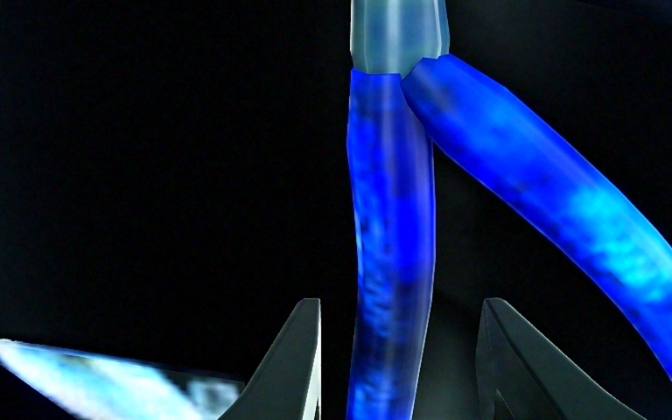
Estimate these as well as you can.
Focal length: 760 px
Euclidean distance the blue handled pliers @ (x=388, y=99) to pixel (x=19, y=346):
9.8 cm
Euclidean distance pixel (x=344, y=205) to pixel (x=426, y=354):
3.6 cm
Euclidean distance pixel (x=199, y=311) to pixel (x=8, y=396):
5.4 cm
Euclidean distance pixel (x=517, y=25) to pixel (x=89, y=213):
8.1 cm
